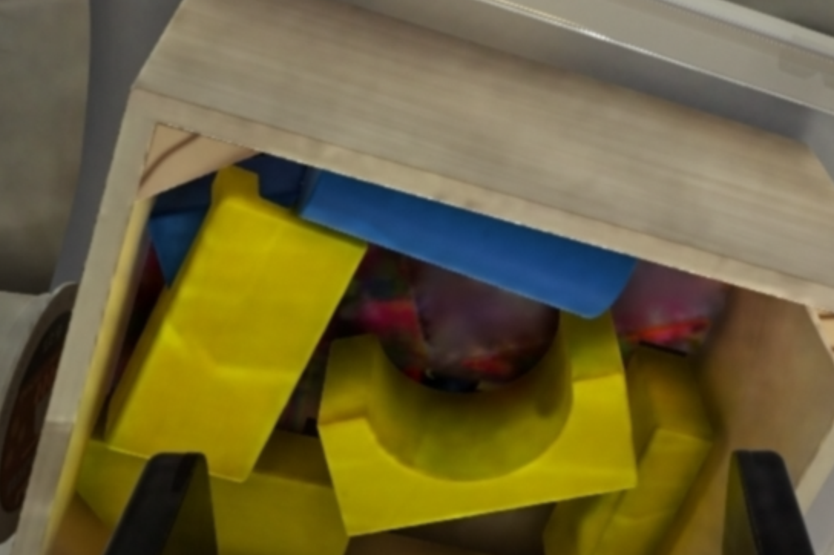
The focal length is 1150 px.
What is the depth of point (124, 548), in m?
0.14
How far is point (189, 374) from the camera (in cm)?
22.0
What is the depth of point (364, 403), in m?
0.23
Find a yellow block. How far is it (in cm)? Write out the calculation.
Pixel: (272, 316)
Edge pixels: (158, 299), (304, 368)
Size in pixels = √((304 − 158)² + (368 − 299)²) = 161 px
Actual size ≈ 3.1 cm
Depth = focal length × actual size ÷ size in pixels = 1150 × 3.1 ÷ 161 = 22.1 cm
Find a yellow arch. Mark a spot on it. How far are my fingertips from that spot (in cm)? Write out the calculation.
Where the fingertips would meet: pixel (470, 467), depth ≈ 16.8 cm
Yellow arch: pixel (454, 456), depth ≈ 23.6 cm
Forward = object depth − fingertip depth = 23.6 − 16.8 = 6.8 cm
Right of the fingertips ≈ -0.6 cm
Down from the fingertips ≈ 1.8 cm
Total distance = √(forward² + right² + down²) = √(6.8² + (-0.6)² + 1.8²) = 7.1 cm
